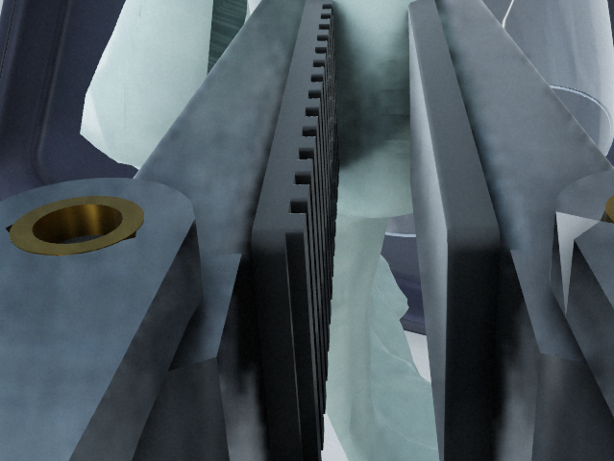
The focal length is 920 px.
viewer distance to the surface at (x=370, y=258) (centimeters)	12.9
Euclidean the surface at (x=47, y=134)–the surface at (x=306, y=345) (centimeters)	52.4
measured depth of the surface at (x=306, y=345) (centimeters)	5.7
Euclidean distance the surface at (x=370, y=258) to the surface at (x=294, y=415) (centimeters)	7.1
